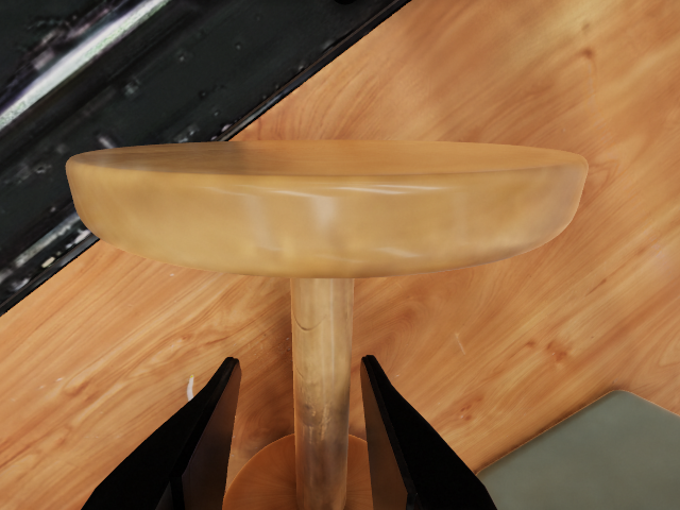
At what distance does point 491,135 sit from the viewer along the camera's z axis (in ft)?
0.734

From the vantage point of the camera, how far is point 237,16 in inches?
6.49

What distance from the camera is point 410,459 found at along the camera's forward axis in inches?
4.19

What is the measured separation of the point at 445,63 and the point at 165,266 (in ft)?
0.661

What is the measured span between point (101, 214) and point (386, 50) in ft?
0.595

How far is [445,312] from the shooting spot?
253 mm

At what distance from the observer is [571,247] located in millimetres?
268

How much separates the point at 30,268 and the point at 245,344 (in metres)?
0.125

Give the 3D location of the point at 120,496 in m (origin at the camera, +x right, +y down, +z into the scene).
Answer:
(-0.060, 0.066, 0.088)

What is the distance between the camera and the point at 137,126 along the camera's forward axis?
0.165 metres

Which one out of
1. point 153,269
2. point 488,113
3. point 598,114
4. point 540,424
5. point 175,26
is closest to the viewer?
point 175,26

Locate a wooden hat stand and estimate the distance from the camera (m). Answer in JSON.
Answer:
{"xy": [264, 214], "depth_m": 0.051}

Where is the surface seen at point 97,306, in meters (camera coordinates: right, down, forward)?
(-0.139, 0.029, 0.184)

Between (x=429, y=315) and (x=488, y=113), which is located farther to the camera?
(x=429, y=315)

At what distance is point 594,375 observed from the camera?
0.317m

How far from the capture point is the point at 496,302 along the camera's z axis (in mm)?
263

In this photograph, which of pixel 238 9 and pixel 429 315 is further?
pixel 429 315

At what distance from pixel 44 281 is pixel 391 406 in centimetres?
20.4
